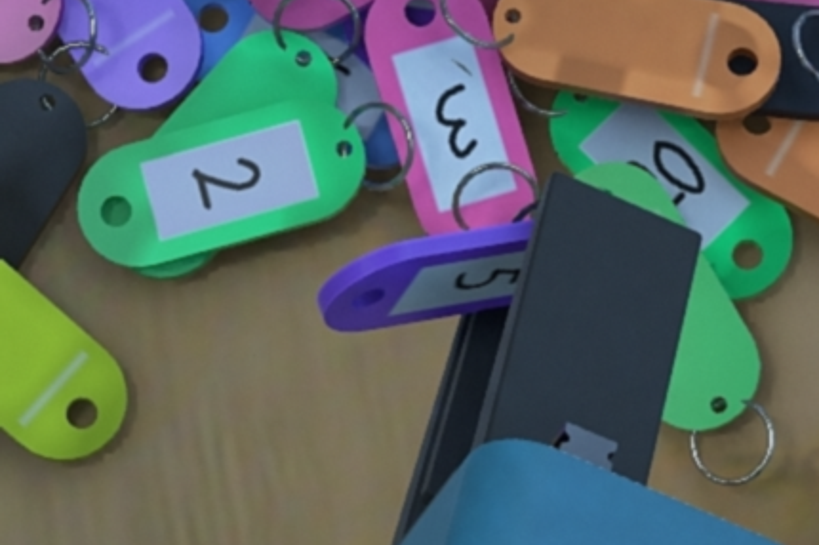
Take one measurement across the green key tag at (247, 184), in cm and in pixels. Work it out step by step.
Real size: about 2.2 cm
Edges: (228, 116), (262, 238)
Size in the image = sqrt((262 - 228)^2 + (238 - 116)^2) = 127 px
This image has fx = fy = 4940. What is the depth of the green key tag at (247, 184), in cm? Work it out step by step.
Depth = focal length * real size / size in the image = 4940 * 2.2 / 127 = 85.6 cm
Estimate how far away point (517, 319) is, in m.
0.685
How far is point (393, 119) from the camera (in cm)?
83.6
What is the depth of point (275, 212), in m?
0.832
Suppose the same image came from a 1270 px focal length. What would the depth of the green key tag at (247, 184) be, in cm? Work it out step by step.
Depth = focal length * real size / size in the image = 1270 * 2.2 / 127 = 22.0 cm
